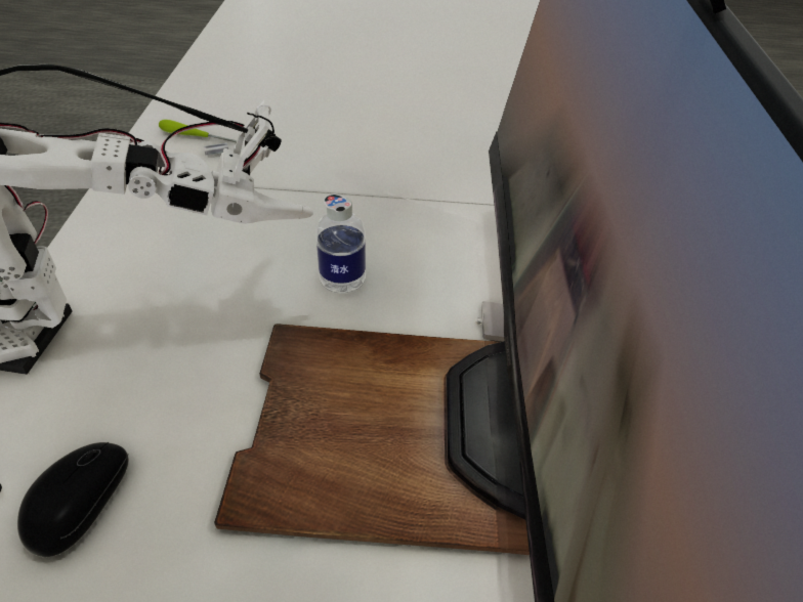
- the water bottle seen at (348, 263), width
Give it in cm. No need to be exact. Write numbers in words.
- Six centimetres
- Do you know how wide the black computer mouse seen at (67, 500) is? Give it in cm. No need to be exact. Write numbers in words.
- Seven centimetres
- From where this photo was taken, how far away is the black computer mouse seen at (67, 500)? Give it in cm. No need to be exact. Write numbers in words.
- Fifty-eight centimetres
